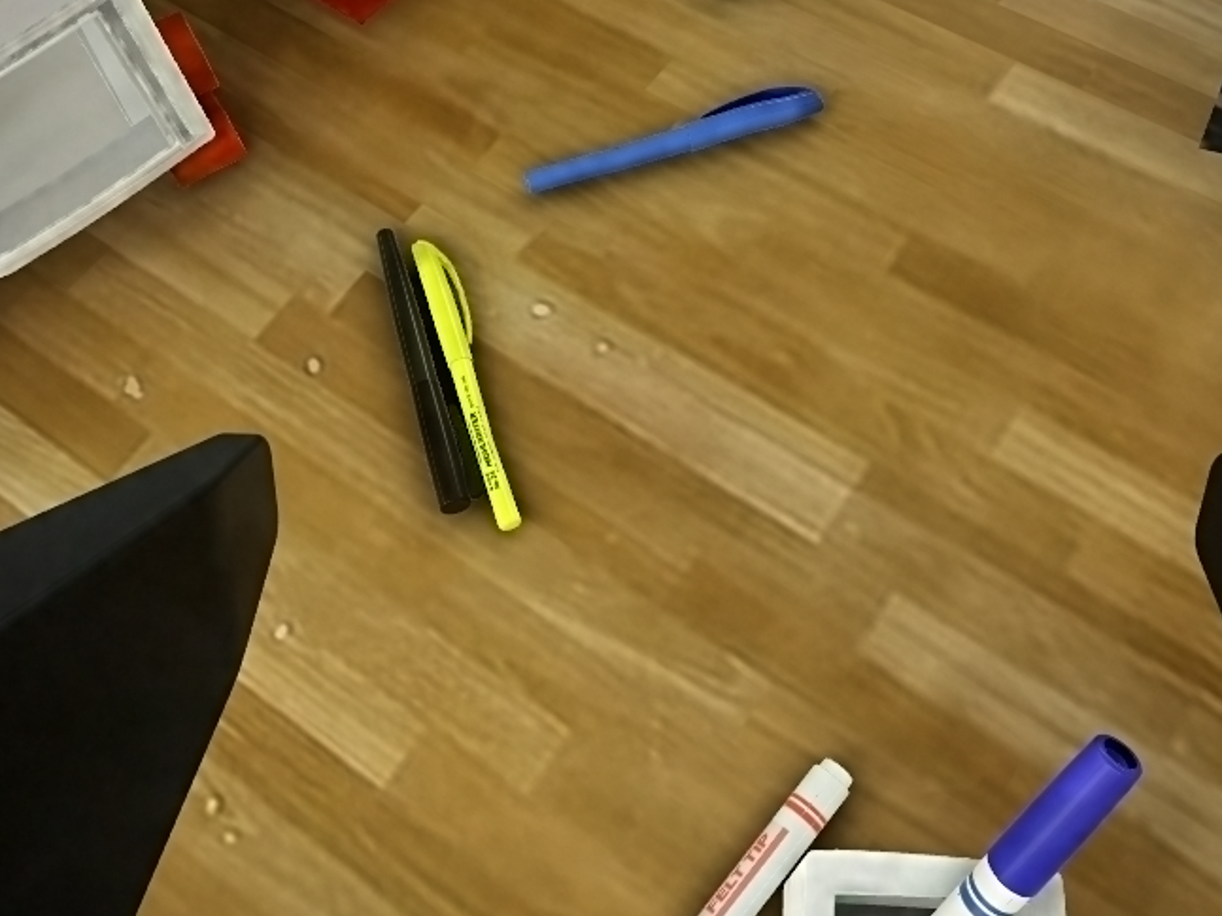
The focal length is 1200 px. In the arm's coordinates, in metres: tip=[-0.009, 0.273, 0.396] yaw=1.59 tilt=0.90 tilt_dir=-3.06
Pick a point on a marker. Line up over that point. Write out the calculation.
Marker: pixel (763, 858)
Going straight down, the gripper lands at: (722, 862)
Gap right in the picture ≈ 0.014 m
Gap up in the picture ≈ 0.000 m
Picture right, in the arm's axes = (cos(yaw), sin(yaw)) = (cos(1.59), sin(1.59)) = (-0.019, 1.000)
Picture up, in the arm's axes = (-sin(yaw), cos(yaw)) = (-1.000, -0.019)
Move = gap right · picture right + gap up · picture up = 0.014 · (-0.019, 1.000) + 0.000 · (-1.000, -0.019) = (0.000, 0.014) m
Target = tip + move = (-0.009, 0.273) + (0.000, 0.014) = (-0.009, 0.287) m
Length of the move = √(0.000² + 0.014²) = 0.014 m
Lined up before the move (within 0.02 m)? 0.014 < 0.02, so yes
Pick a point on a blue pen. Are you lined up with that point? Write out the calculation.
Blue pen: pixel (543, 182)
Going straight down, the gripper lands at: (722, 862)
Gap right in the picture ≈ -0.073 m
Gap up in the picture ≈ 0.277 m
Picture right, in the arm's axes = (cos(yaw), sin(yaw)) = (cos(1.59), sin(1.59)) = (-0.019, 1.000)
Picture up, in the arm's axes = (-sin(yaw), cos(yaw)) = (-1.000, -0.019)
Move = gap right · picture right + gap up · picture up = -0.073 · (-0.019, 1.000) + 0.277 · (-1.000, -0.019) = (-0.276, -0.078) m
Target = tip + move = (-0.009, 0.273) + (-0.276, -0.078) = (-0.285, 0.195) m
Length of the move = √((-0.276)² + (-0.078)²) = 0.287 m
Lined up (within 0.02 m)? 0.287 ≥ 0.02, so no
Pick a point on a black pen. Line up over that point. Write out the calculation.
Black pen: pixel (459, 482)
Going straight down, the gripper lands at: (722, 862)
Gap right in the picture ≈ -0.097 m
Gap up in the picture ≈ 0.134 m
Picture right, in the arm's axes = (cos(yaw), sin(yaw)) = (cos(1.59), sin(1.59)) = (-0.019, 1.000)
Picture up, in the arm's axes = (-sin(yaw), cos(yaw)) = (-1.000, -0.019)
Move = gap right · picture right + gap up · picture up = -0.097 · (-0.019, 1.000) + 0.134 · (-1.000, -0.019) = (-0.132, -0.100) m
Target = tip + move = (-0.009, 0.273) + (-0.132, -0.100) = (-0.141, 0.173) m
Length of the move = √((-0.132)² + (-0.100)²) = 0.166 m
Lined up before the move (within 0.02 m)? 0.166 ≥ 0.02, so no
